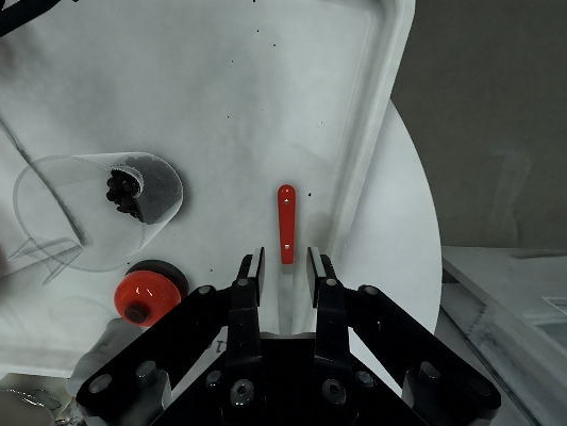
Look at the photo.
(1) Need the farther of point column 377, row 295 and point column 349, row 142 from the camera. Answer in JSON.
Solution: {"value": "point column 349, row 142"}
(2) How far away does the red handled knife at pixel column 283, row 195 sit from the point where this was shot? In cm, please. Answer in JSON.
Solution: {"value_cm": 22.1}
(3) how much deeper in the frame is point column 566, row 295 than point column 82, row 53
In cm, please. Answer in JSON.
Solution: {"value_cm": 57.3}
